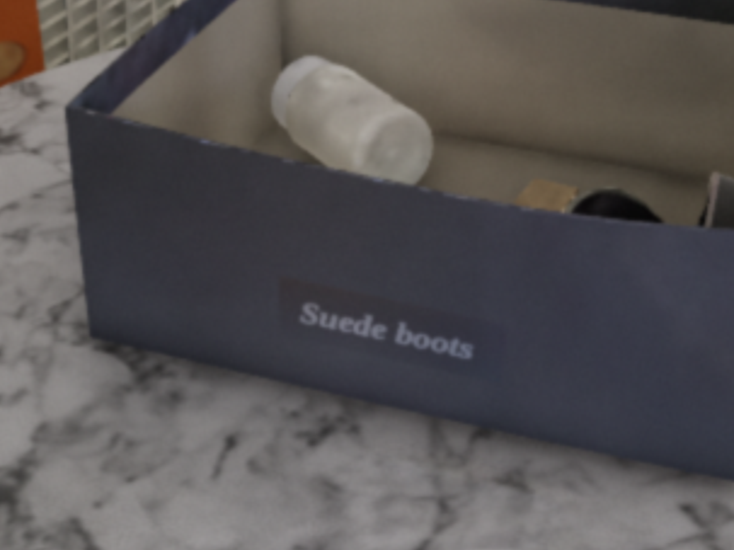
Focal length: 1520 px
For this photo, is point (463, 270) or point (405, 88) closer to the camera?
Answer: Point (463, 270).
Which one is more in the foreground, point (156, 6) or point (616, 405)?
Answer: Point (616, 405).
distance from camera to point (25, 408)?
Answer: Roughly 0.66 meters.
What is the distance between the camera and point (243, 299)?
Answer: Roughly 0.66 meters.
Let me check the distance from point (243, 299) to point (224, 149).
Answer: Roughly 0.08 meters.
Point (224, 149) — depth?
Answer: Roughly 0.62 meters.
